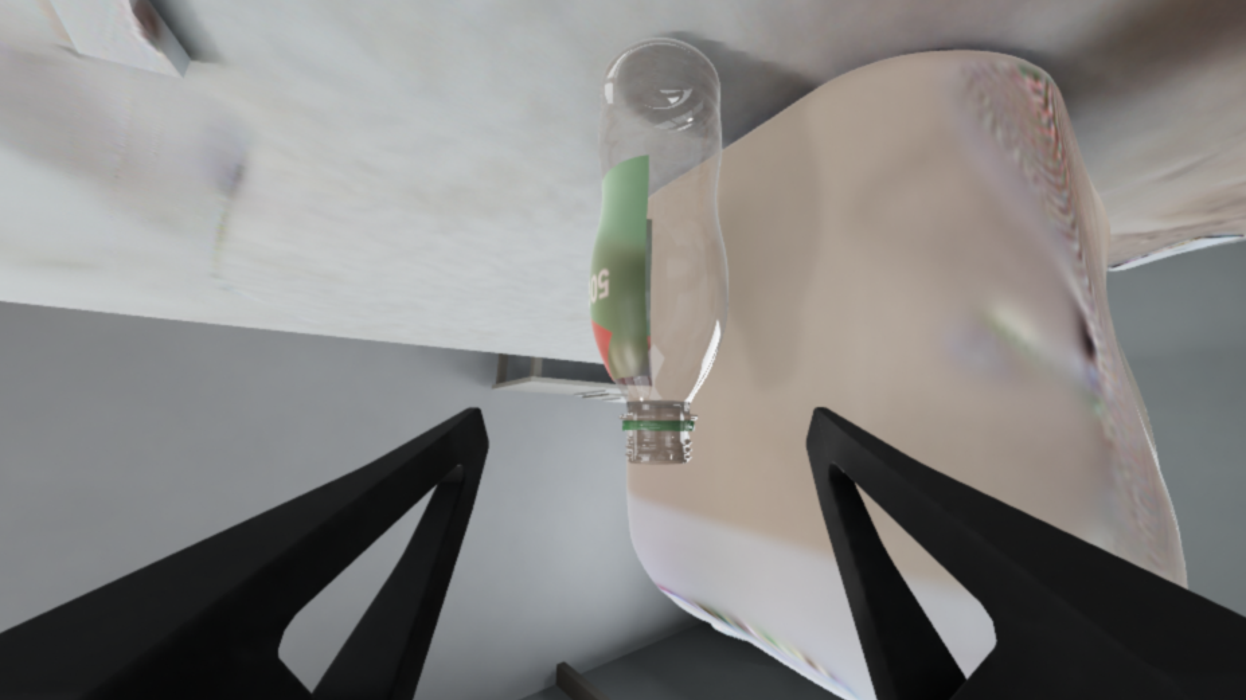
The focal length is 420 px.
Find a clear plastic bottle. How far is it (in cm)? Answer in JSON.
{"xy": [640, 300], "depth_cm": 15.7}
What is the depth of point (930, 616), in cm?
14.5
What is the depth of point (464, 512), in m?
0.101
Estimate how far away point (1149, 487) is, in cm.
14.4
